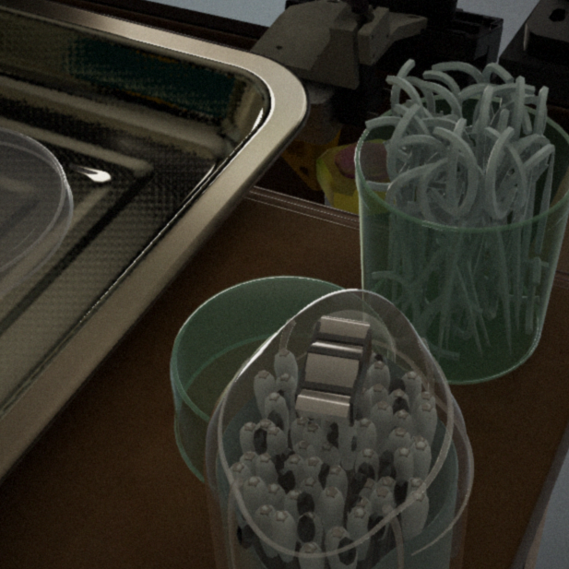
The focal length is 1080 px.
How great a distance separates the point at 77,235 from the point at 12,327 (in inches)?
1.79

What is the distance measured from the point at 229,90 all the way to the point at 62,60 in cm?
7.6

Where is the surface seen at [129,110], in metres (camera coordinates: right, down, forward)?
(-0.059, -0.067, 0.414)

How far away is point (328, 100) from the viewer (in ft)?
1.462

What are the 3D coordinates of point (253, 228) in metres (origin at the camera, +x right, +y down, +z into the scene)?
(-0.011, -0.019, 0.368)

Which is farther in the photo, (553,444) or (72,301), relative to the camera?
(72,301)

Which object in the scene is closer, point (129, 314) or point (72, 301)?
point (129, 314)

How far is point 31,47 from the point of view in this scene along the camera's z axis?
429 mm

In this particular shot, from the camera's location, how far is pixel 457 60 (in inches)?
19.87

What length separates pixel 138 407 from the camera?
0.313m

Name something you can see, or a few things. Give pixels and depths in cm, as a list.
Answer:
- white floss picks [443,202]: 27.6 cm

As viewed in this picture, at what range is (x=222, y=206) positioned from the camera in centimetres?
33.6

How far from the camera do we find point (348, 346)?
0.197 m

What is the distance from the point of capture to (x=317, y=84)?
453 millimetres

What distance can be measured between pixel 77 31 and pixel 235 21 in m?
0.256

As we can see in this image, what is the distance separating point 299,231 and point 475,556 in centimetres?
13.4

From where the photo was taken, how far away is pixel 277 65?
392mm

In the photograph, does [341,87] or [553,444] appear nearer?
[553,444]
